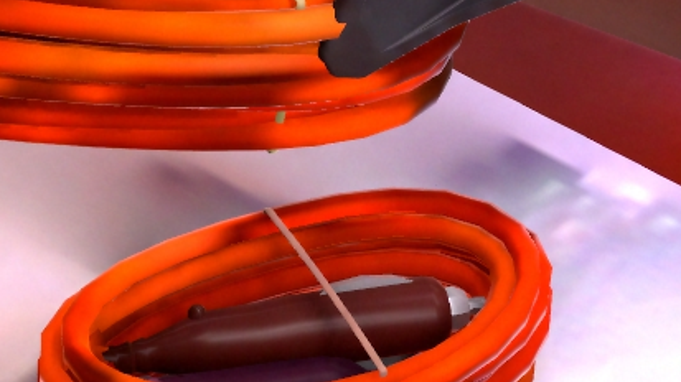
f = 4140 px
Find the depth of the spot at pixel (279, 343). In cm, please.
Approx. 106.5 cm.

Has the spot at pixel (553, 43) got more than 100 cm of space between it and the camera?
Yes.

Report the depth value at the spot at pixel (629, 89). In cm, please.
Approx. 168.7 cm.

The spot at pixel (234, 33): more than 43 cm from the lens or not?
Yes.

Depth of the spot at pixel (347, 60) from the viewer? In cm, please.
Approx. 88.3 cm.

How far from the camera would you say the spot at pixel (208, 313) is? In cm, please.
Approx. 106.7 cm.

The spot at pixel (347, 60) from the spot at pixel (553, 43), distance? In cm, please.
Approx. 83.1 cm.

